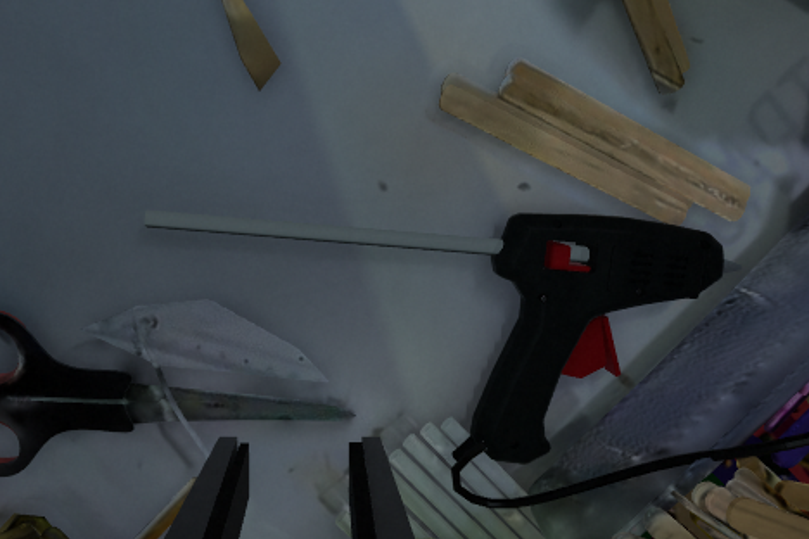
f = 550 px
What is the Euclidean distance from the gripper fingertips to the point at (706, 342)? 0.207 m
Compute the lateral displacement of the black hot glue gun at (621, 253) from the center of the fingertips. right by 0.127 m
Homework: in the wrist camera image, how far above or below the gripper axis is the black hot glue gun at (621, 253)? up by 0.035 m
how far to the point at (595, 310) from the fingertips 0.159 m
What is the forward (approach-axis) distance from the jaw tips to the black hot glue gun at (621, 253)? 0.105 m
